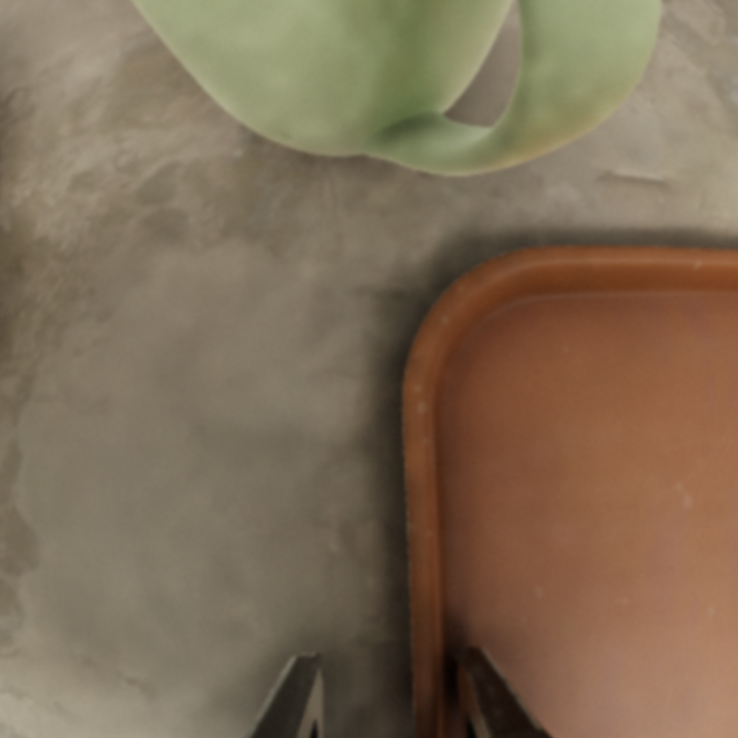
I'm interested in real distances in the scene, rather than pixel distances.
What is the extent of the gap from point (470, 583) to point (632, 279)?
0.258ft

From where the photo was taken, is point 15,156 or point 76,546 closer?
point 76,546

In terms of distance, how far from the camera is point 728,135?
0.12 m

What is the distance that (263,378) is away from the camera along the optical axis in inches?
4.68

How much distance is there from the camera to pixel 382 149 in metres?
0.10

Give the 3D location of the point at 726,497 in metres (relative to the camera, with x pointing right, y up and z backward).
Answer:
(0.088, -0.030, -0.105)

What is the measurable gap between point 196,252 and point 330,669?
0.351ft

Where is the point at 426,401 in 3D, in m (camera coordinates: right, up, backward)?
(0.011, -0.006, -0.101)

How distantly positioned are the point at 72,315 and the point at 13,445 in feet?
0.13

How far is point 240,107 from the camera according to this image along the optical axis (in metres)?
0.10

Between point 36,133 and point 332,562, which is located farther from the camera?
point 36,133

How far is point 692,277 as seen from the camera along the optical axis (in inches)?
4.26

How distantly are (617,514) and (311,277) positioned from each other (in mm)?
90

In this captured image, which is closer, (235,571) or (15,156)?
(235,571)

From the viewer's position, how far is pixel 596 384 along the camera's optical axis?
0.11 meters

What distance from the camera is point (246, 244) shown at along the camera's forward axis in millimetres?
125

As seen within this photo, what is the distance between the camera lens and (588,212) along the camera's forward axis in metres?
0.12

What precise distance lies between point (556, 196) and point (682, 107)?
0.06 m

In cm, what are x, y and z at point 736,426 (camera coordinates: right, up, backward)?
(9.2, -1.3, -10.8)

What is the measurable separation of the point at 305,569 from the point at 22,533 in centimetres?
8.1

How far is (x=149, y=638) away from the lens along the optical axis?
11.0cm
